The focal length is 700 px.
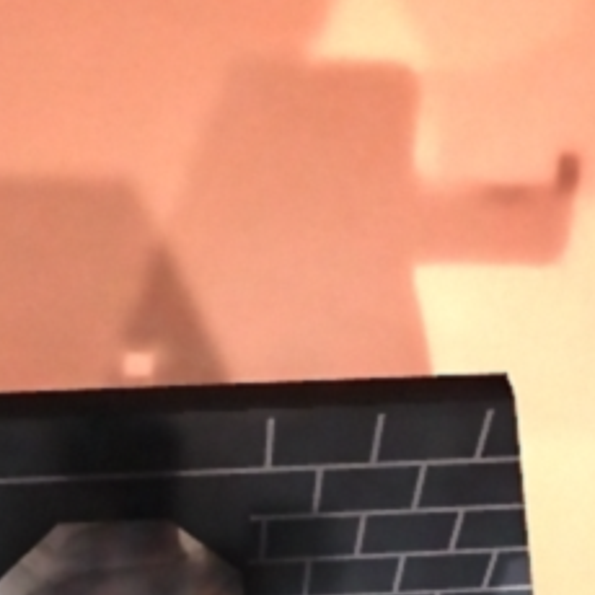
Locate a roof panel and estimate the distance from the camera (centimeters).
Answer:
[50,549], 8.6 centimeters

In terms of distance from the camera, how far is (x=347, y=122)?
6.15 inches

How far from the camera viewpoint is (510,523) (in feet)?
0.33

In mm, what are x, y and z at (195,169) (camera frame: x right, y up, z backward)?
(-23, 26, -155)

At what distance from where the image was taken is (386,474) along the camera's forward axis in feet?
0.31

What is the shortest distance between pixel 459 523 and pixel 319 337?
0.241ft

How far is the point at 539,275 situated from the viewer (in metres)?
0.17

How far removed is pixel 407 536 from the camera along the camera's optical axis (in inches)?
3.91

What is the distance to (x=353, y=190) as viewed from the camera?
0.16m

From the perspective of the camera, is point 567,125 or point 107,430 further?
point 567,125

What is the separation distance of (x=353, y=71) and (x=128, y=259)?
6.0 centimetres

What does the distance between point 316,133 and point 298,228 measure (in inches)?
0.76

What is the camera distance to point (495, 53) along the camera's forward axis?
156 millimetres

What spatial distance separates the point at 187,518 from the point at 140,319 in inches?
3.10

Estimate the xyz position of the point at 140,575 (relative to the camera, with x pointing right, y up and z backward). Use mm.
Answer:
(-20, -36, -84)

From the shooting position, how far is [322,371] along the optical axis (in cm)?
17.0
